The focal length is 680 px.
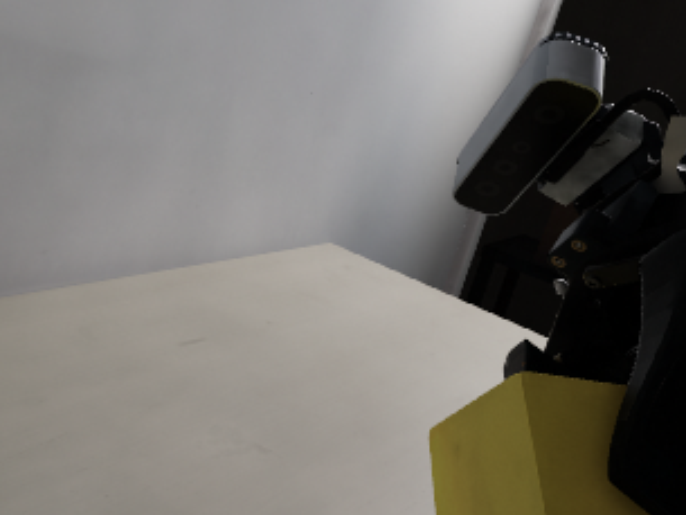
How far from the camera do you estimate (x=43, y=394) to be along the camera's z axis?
477 millimetres

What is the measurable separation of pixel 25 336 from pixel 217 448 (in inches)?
7.70

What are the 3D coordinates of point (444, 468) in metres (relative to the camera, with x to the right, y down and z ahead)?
(0.027, 0.065, 0.232)

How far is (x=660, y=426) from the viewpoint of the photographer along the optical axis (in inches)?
7.75

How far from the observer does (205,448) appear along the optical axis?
0.488 m

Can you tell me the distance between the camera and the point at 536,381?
198 mm

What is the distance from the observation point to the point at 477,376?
0.771 meters

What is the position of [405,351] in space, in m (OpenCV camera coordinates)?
(0.055, 0.099, 0.773)

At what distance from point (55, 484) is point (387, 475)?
9.69 inches

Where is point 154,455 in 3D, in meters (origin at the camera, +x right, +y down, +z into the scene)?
(-0.132, 0.135, 0.460)

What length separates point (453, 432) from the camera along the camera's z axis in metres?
0.229

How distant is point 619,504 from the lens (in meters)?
0.188

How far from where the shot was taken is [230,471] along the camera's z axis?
475mm

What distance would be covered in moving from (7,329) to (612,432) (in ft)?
1.618

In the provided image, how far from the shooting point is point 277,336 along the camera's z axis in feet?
2.319

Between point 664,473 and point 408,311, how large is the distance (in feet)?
2.323

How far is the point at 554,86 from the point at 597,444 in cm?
11.2
